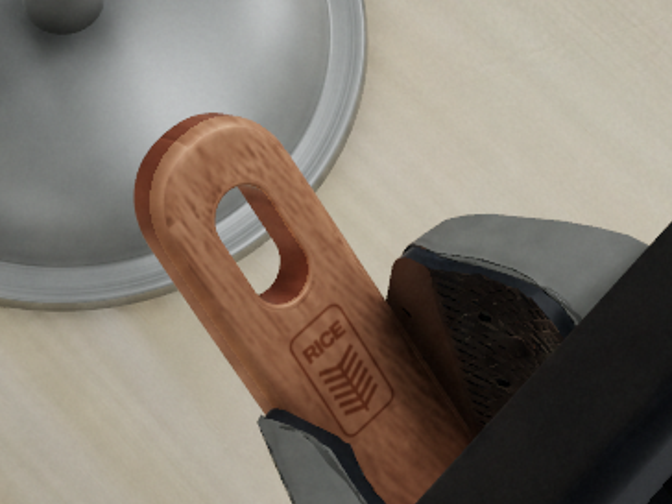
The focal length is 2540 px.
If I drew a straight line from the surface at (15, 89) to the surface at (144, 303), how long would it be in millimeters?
approximately 61 mm
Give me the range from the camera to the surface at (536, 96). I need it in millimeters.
approximately 640 mm
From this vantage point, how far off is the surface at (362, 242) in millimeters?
approximately 622 mm
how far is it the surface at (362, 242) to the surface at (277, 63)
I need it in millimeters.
approximately 50 mm
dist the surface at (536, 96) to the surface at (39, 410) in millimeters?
approximately 148 mm
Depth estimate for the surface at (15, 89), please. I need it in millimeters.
approximately 619 mm
